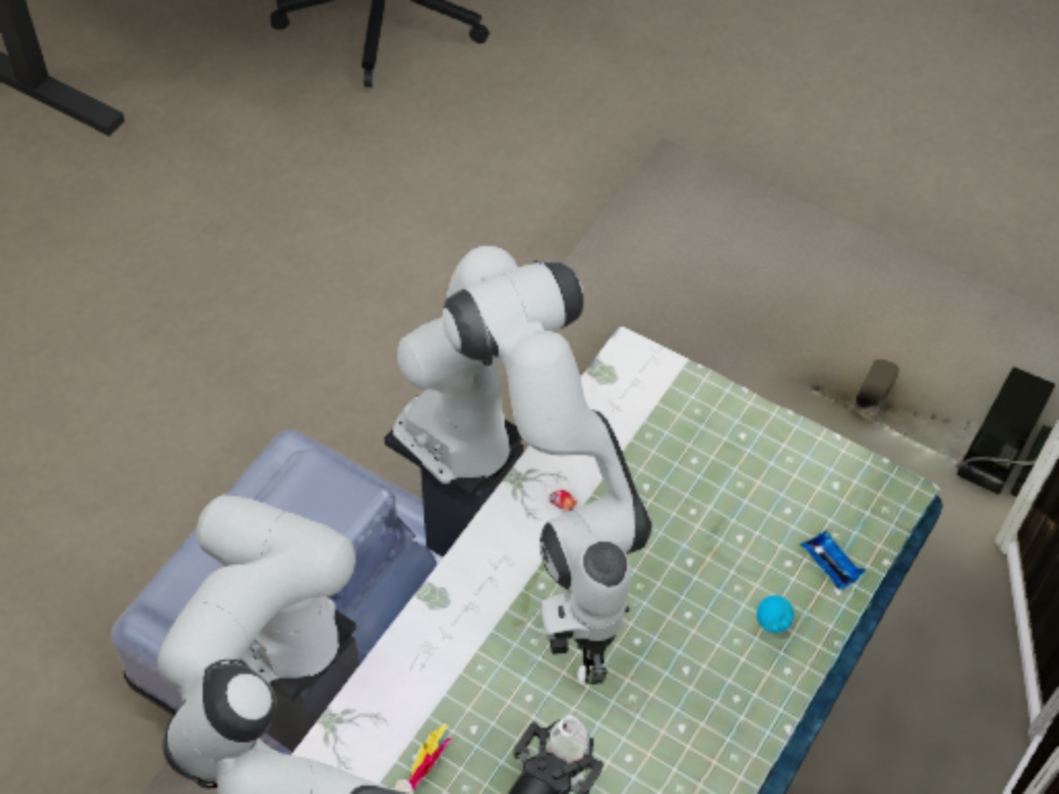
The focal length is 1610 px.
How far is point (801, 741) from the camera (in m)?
2.707
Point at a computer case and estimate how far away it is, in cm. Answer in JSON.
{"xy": [1002, 422], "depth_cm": 392.5}
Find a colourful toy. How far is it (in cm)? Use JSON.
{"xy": [429, 753], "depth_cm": 267.2}
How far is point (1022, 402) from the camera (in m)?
3.961
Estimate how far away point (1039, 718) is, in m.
3.438
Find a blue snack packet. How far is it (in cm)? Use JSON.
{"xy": [818, 544], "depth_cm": 290.5}
